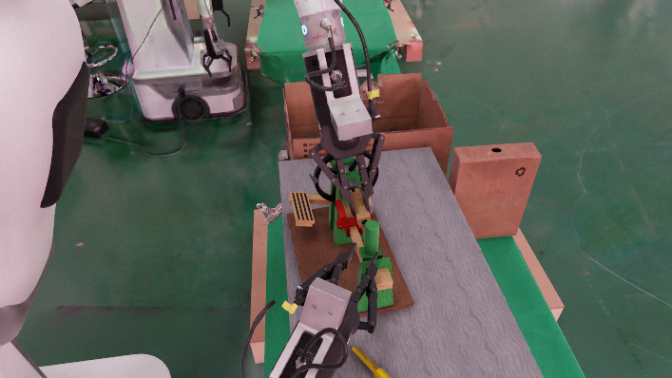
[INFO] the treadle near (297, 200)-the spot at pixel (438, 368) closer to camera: the spot at pixel (438, 368)
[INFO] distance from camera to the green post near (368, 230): 27 in
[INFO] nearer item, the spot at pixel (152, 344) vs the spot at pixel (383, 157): the spot at pixel (383, 157)
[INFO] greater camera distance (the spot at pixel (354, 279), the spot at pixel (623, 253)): the spot at pixel (623, 253)
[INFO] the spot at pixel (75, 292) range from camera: 75 in
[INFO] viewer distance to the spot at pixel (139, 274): 77 in
